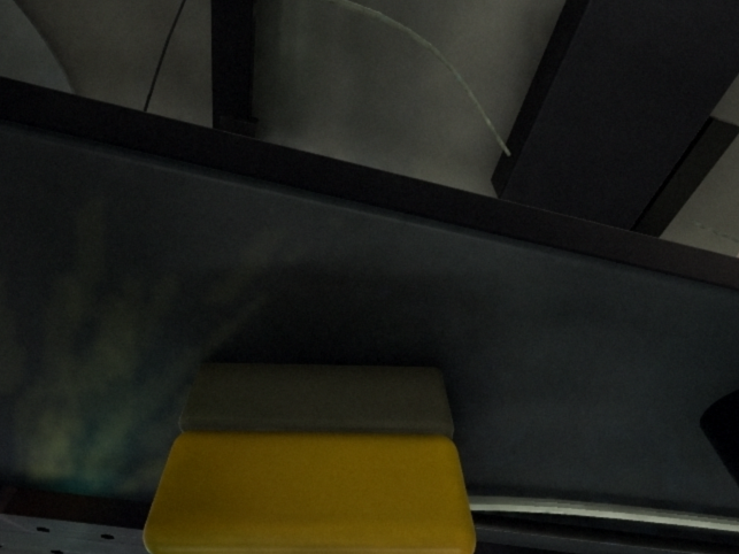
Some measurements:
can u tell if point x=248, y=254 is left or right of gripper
Hmm, left.
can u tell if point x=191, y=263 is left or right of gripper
Hmm, left.
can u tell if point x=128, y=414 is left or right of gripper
Hmm, left.
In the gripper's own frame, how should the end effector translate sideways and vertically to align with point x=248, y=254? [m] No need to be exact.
It's 0.02 metres to the left and 0.07 metres up in the gripper's frame.
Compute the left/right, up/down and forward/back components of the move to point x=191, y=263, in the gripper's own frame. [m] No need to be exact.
The TCP reaches point x=191, y=263 after a tool-frame translation of 0.03 metres to the left, 0.07 metres up and 0.03 metres forward.
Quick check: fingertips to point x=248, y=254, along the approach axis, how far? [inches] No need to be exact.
Estimated 1 inch.
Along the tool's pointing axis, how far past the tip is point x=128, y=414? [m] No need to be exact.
Close to 0.04 metres.
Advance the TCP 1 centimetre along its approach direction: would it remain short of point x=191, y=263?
Yes.
